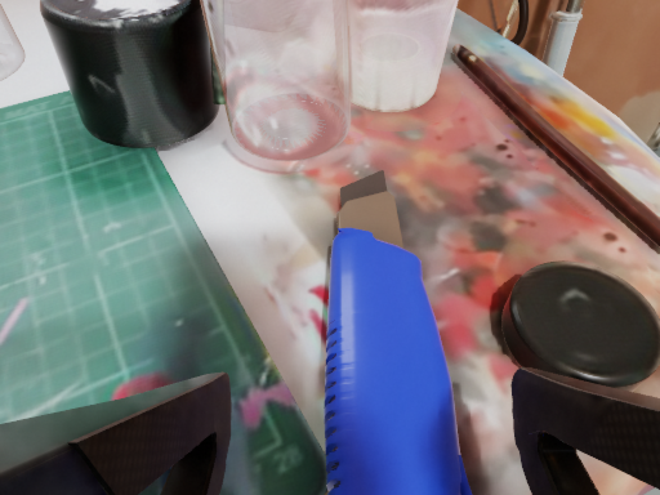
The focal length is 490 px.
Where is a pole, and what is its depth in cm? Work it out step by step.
Location: (554, 48)
Edges: (549, 30), (573, 38)
Apparent span = √((573 - 549)² + (38 - 30)²) = 25 px
Actual span ≈ 3.0 cm
Distance = focal length · actual span / apparent span = 490 · 3.0 / 25 = 58.8 cm
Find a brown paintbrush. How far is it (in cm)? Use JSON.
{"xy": [517, 107], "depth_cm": 21.7}
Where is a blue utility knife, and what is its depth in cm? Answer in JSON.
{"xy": [379, 431], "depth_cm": 11.5}
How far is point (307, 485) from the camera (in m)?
0.119
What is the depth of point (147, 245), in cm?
17.1
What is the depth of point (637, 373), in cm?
12.7
